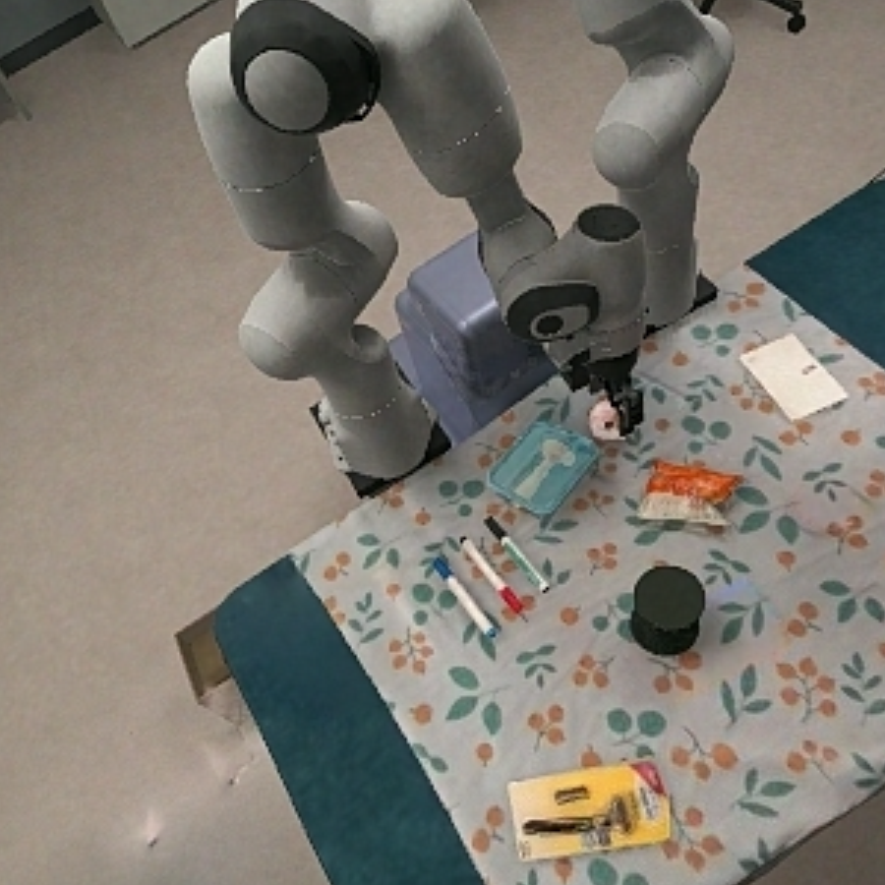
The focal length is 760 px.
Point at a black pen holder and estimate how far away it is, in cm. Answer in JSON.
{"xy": [674, 620], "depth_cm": 90.8}
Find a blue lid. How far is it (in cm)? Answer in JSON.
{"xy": [553, 446], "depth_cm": 112.2}
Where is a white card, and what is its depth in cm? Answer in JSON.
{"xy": [800, 376], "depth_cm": 113.3}
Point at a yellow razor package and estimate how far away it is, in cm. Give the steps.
Position in the image: (541, 803)
Edge pixels: (510, 821), (666, 797)
Span in pixels = sqrt((666 - 510)**2 + (821 - 797)**2) = 158 px
Physical span ~ 18.8 cm
Distance = focal length * physical span / span in pixels = 760 * 18.8 / 158 = 90.4 cm
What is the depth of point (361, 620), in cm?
110.7
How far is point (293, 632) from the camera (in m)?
1.124
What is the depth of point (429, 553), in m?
1.135
